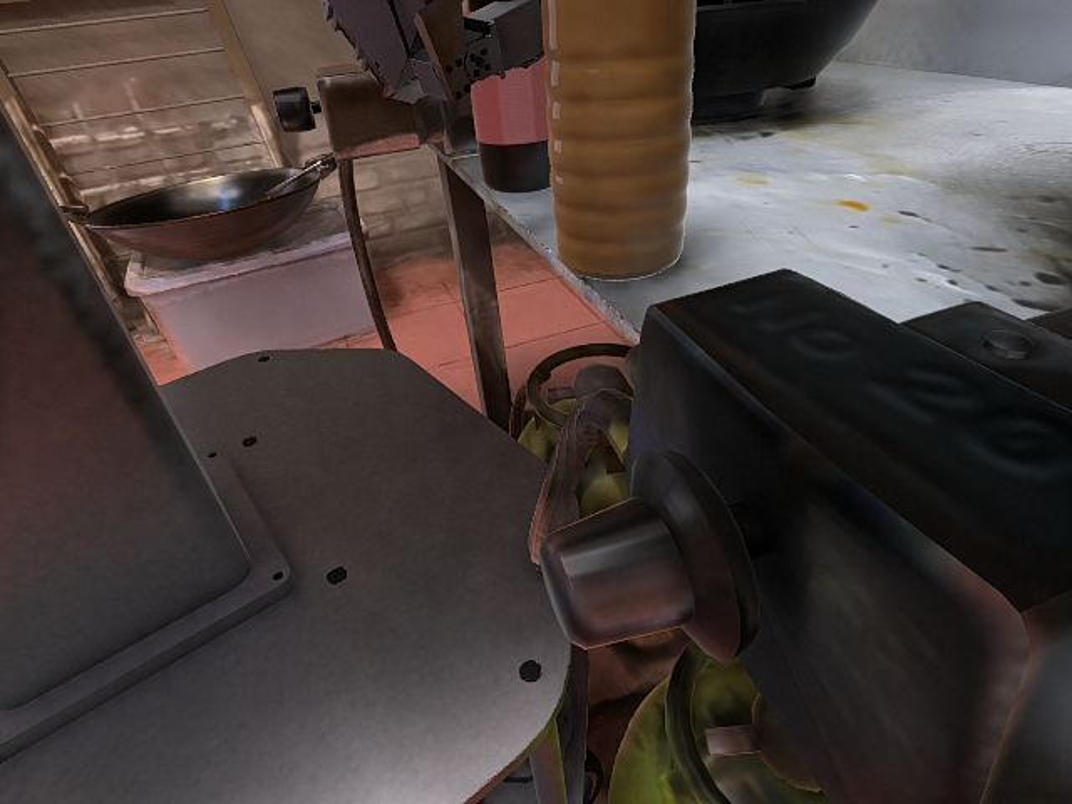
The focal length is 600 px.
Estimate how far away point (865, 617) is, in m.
0.087
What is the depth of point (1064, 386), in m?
0.134
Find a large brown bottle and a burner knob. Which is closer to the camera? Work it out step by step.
Large brown bottle: at (618, 203), depth ≈ 30.5 cm
Burner knob: at (620, 580), depth ≈ 9.6 cm
Depths: 9.6 < 30.5
Closer: burner knob
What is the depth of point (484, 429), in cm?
49.9
